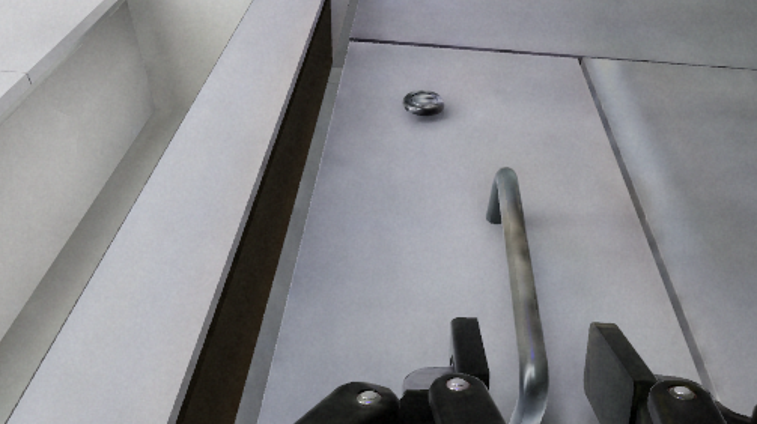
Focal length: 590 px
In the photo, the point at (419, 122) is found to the left of the gripper.
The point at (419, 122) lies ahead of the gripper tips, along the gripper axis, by 15.2 cm.
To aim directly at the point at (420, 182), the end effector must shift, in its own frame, up.
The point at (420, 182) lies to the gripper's left.
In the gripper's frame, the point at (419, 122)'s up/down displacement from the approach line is 5.2 cm up.
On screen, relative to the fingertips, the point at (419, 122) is higher.
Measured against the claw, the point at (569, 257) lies right.
